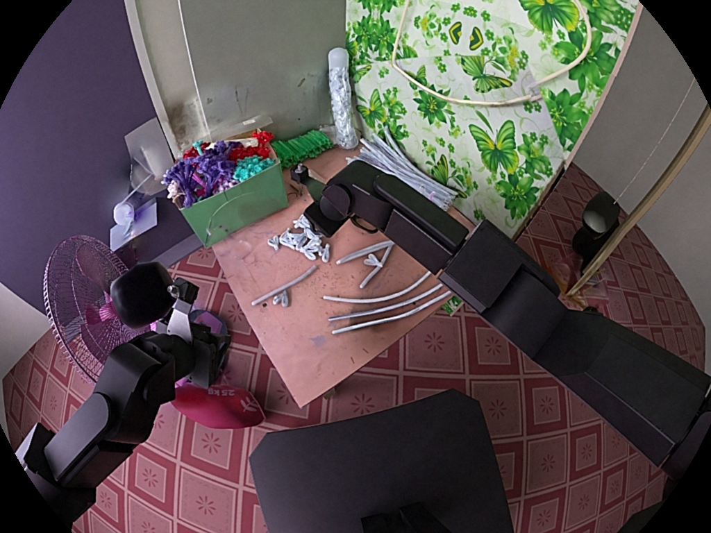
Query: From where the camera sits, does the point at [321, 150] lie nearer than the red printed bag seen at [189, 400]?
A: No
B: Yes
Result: A
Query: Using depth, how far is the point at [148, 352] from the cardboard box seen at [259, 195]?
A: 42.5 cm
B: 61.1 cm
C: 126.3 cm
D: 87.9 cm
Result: A
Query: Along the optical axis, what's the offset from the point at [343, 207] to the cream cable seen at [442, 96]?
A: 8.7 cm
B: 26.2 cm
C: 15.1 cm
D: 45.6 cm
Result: A
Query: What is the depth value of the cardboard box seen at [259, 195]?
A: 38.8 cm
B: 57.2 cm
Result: B
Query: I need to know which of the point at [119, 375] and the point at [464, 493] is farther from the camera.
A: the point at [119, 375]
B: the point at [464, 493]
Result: B
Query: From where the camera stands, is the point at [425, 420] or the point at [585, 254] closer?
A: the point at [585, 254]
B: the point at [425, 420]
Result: B
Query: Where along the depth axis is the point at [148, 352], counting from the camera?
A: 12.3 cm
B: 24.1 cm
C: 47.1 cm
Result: B
